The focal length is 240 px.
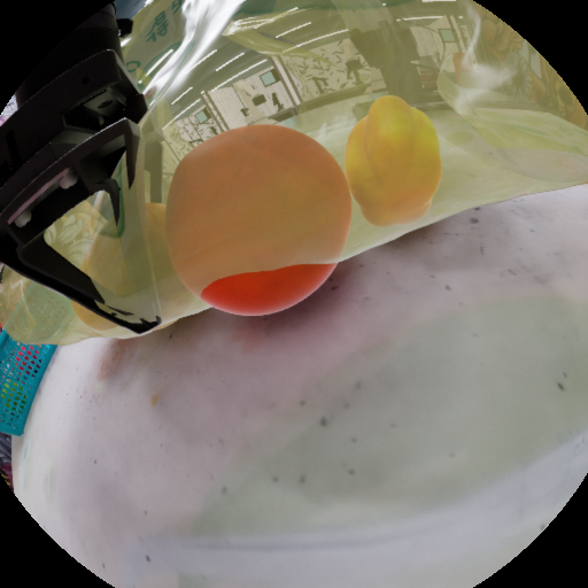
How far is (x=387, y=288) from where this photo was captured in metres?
0.083

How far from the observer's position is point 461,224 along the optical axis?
8.6cm

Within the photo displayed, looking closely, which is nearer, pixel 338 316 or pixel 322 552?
pixel 322 552

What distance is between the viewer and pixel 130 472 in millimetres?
69

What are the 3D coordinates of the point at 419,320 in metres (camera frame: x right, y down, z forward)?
(0.041, 0.009, 0.069)

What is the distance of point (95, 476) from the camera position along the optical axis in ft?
0.234

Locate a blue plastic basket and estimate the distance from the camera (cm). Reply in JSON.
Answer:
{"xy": [46, 358], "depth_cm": 23.4}

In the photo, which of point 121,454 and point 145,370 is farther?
point 145,370

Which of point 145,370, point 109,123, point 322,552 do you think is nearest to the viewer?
point 322,552

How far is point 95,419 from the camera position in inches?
4.01

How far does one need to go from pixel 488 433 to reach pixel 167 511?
0.109m

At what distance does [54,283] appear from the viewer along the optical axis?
0.053 metres

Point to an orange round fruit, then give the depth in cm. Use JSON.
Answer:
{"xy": [271, 289], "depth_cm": 6.7}

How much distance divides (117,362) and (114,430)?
0.055 m

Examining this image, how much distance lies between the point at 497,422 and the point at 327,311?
69 mm

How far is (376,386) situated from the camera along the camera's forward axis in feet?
0.204

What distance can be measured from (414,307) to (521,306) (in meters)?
0.040

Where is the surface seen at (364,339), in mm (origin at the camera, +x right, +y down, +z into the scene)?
(23, 15, 74)

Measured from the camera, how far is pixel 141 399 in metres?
0.098
